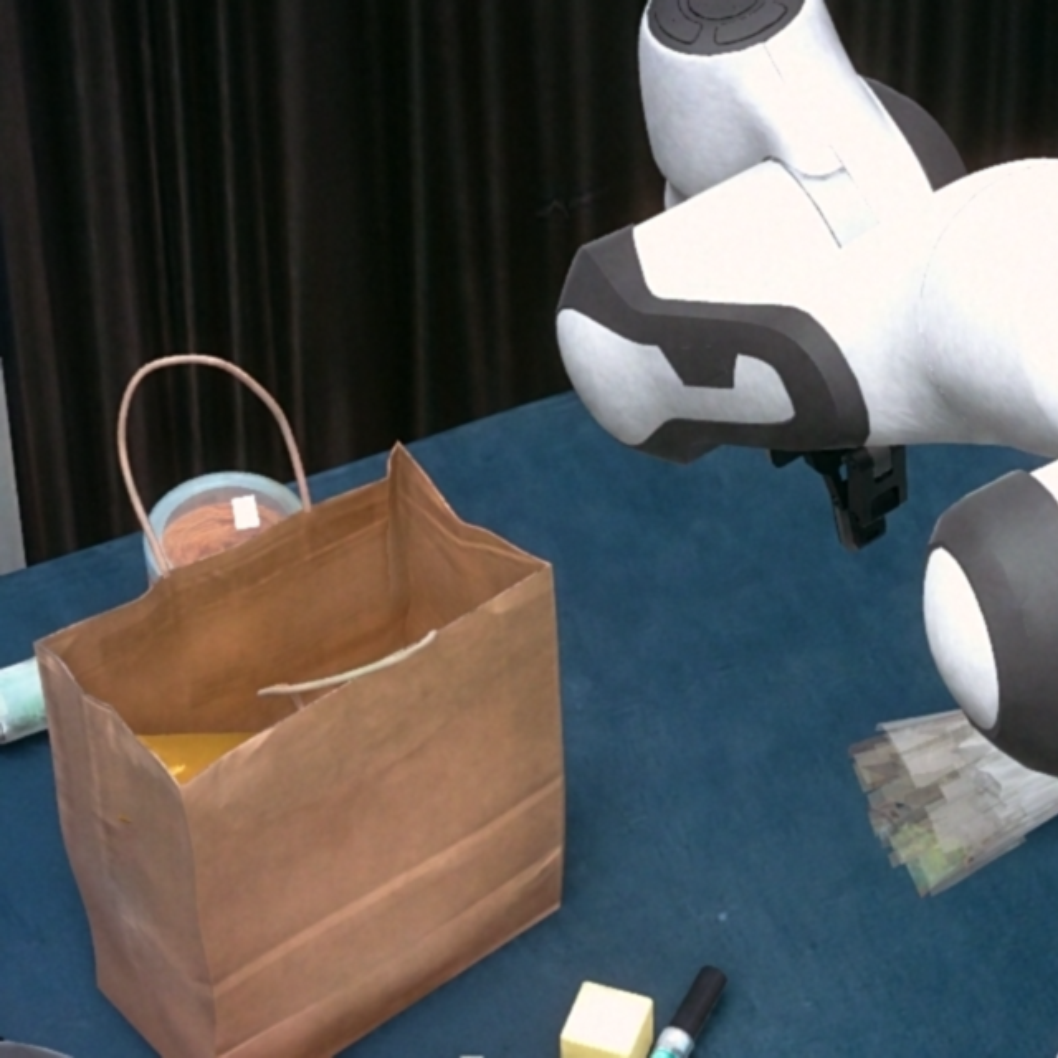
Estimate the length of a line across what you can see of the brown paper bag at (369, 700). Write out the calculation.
Actual span: about 23.9 cm
Edge pixels: (46, 716), (560, 691)
Span in pixels = sqrt((560 - 46)^2 + (716 - 691)^2) = 515 px
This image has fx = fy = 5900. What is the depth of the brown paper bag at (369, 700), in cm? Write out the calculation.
Depth = focal length * actual span / span in pixels = 5900 * 23.9 / 515 = 273.8 cm
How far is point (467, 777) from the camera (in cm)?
272.6
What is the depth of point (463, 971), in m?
2.831
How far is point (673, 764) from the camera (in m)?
2.916
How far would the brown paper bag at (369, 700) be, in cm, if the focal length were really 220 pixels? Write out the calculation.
Depth = focal length * actual span / span in pixels = 220 * 23.9 / 515 = 10.2 cm
